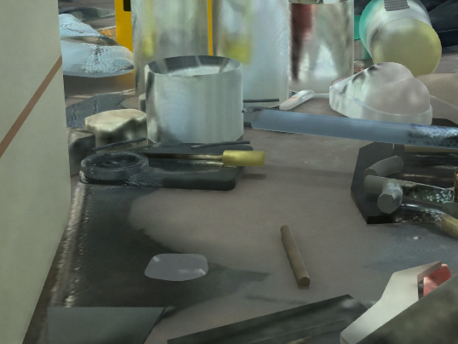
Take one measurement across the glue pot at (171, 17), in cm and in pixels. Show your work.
Real size ≈ 7.6 cm
Edges: (131, 11), (208, 24)
Size in pixels = sqrt((208 - 131)^2 + (24 - 11)^2) = 78 px
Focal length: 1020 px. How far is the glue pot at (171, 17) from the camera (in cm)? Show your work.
Distance from the camera = focal length * real size / size in pixels = 1020 * 7.6 / 78 = 99.4 cm
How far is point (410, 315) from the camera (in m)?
0.377
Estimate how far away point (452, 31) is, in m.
1.225
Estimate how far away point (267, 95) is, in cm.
97.0
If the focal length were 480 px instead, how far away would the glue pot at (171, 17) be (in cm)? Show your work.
Distance from the camera = focal length * real size / size in pixels = 480 * 7.6 / 78 = 46.8 cm
